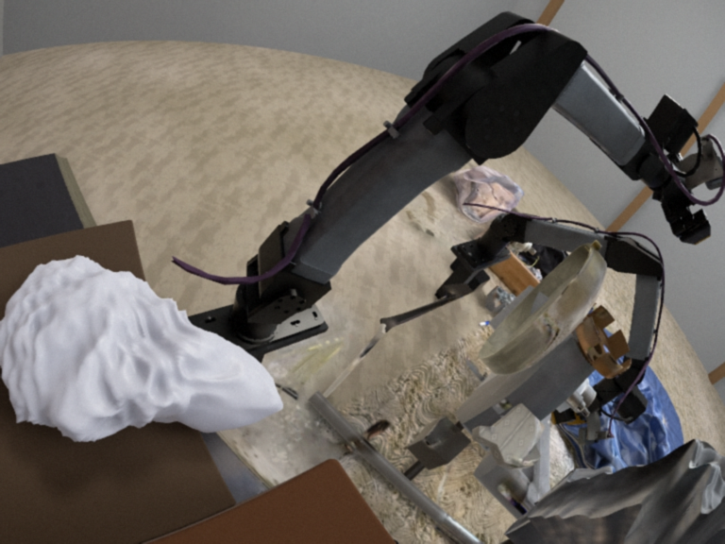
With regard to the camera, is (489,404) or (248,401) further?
(489,404)

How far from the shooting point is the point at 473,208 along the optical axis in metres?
1.341

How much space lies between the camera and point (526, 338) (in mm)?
369

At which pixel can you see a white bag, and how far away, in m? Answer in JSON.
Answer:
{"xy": [132, 361], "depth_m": 0.123}

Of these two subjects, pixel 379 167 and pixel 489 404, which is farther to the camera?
pixel 489 404

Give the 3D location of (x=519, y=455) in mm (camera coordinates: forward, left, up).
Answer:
(343, -189, -221)

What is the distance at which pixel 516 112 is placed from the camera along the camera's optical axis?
0.219 metres

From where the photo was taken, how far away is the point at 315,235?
314 mm

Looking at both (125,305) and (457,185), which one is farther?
(457,185)

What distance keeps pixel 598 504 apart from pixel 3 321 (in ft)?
1.197

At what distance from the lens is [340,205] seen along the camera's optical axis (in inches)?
11.73

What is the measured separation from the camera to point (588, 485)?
0.185 metres

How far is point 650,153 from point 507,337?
1.247ft

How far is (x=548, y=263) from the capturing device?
121.9 centimetres

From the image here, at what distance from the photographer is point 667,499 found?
0.097 metres

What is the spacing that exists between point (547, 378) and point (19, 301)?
0.519m

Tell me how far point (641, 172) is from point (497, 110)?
257 millimetres

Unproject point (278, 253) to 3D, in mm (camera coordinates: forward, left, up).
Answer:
(341, 86, 19)
